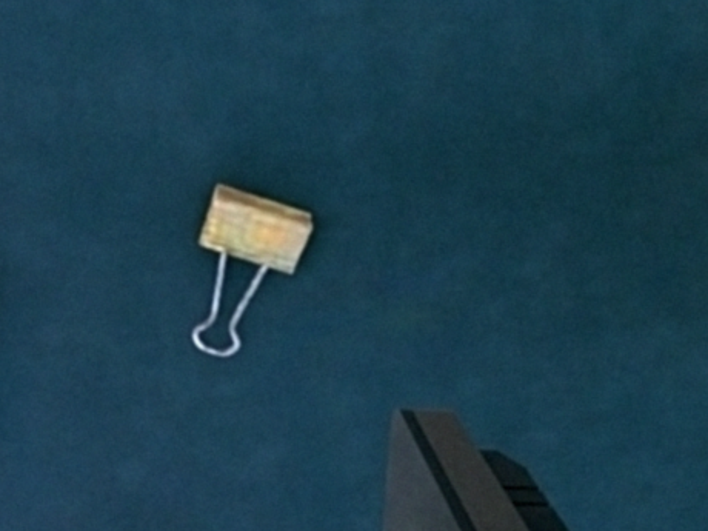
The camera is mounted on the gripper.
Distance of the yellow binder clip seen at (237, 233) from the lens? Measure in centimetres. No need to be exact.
Estimated at 39 centimetres.
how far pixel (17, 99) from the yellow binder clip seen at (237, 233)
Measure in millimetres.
That's roughly 83 millimetres.
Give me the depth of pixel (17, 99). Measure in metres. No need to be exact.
Pixel (17, 99) sits about 0.38 metres away.
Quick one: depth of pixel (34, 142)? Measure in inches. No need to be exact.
Close to 15 inches.
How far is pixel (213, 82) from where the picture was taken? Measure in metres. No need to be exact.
The depth is 0.39 metres.
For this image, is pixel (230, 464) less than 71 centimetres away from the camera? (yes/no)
Yes.
